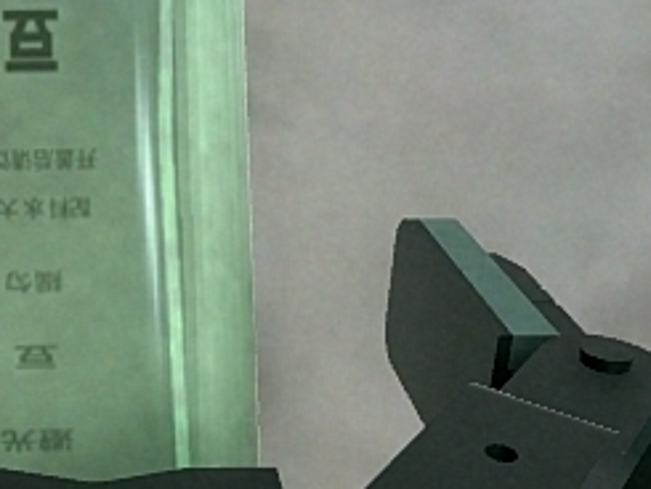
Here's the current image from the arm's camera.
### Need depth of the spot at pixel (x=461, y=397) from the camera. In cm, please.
Around 9.4cm.

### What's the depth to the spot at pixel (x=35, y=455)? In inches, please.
Around 4.9in.

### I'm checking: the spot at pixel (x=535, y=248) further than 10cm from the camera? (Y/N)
Y.

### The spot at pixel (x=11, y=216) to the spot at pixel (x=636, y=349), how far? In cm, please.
Around 7.0cm.

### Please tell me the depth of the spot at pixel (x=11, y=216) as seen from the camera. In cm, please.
Around 12.5cm.

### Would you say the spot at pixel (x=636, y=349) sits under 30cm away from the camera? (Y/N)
Y.

